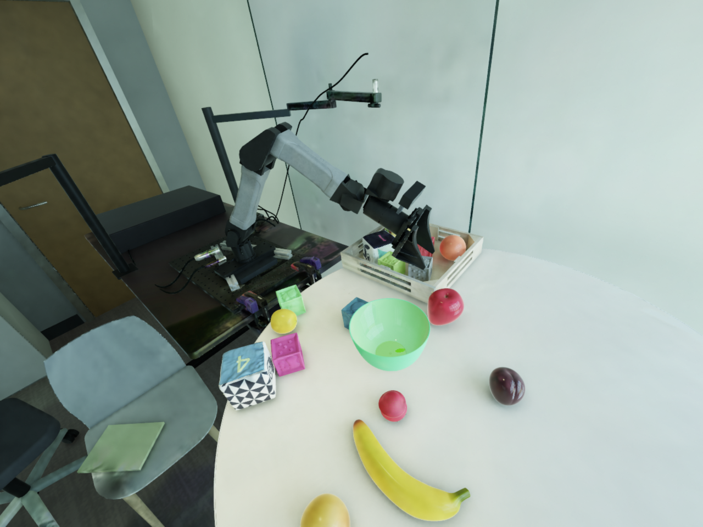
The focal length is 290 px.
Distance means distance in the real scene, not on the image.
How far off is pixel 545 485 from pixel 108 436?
1.510 metres

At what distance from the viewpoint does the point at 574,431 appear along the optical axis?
450mm

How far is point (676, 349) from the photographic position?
0.545 meters

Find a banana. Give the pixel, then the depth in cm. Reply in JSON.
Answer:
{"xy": [383, 465], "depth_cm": 40.8}

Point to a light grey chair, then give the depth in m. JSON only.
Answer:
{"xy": [118, 355], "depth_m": 1.251}

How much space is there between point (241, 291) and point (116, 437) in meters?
0.901

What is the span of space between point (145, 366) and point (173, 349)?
0.129 m

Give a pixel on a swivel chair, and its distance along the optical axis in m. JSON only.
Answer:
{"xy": [19, 438], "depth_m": 1.176}

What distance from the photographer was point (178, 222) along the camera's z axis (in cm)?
133.2

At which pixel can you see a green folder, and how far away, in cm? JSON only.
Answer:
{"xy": [117, 448], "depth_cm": 113.0}

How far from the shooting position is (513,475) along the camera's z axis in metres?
0.414

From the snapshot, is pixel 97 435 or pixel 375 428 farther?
pixel 97 435

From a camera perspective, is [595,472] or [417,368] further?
[417,368]

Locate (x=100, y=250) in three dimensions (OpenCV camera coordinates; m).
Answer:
(-1.068, -0.055, 1.253)

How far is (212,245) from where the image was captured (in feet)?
3.812

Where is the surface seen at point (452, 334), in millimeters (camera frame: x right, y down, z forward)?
(216, 152, 632)

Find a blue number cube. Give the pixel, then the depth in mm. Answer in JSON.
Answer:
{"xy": [252, 382], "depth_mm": 503}

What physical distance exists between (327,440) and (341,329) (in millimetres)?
241

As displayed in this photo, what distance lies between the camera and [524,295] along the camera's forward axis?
70.5 centimetres

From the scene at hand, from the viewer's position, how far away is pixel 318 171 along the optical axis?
0.705 meters

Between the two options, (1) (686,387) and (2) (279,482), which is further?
(1) (686,387)

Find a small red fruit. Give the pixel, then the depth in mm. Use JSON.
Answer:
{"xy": [389, 404], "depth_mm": 473}

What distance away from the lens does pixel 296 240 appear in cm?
114.9
